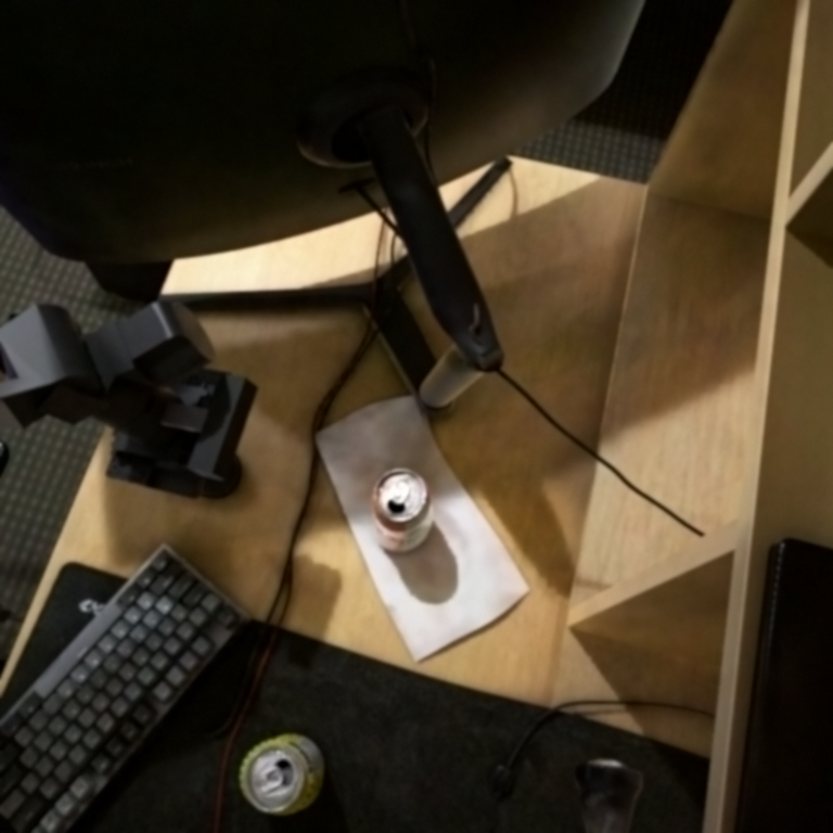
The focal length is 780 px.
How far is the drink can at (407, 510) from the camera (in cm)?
83.3
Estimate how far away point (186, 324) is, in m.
0.642
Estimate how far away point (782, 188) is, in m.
0.491
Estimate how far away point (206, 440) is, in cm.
67.5
